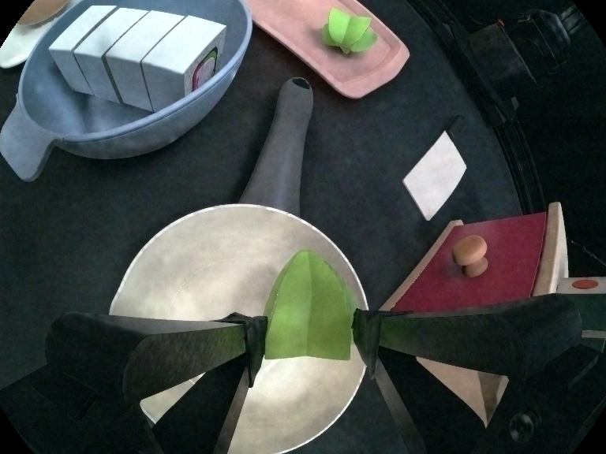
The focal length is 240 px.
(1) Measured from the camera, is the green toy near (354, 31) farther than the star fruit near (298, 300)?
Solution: Yes
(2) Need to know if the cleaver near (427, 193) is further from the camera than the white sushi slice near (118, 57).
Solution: Yes
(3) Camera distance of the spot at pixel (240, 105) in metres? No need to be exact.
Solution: 0.14 m
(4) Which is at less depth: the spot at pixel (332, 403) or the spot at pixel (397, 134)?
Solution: The spot at pixel (332, 403)
